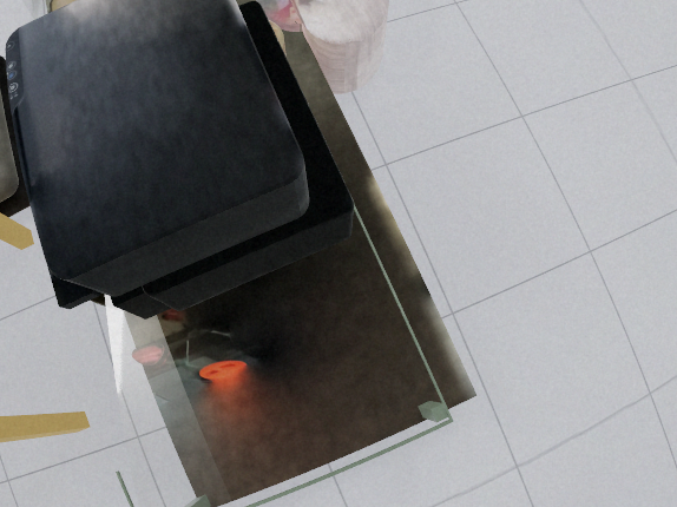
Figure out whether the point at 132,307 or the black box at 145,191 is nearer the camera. The black box at 145,191
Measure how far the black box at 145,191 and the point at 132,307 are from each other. 11 inches
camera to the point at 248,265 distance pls 34 inches
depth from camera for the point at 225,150 26 inches
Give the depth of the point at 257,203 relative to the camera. 26 inches
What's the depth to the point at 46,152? 25 inches
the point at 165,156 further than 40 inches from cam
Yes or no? No
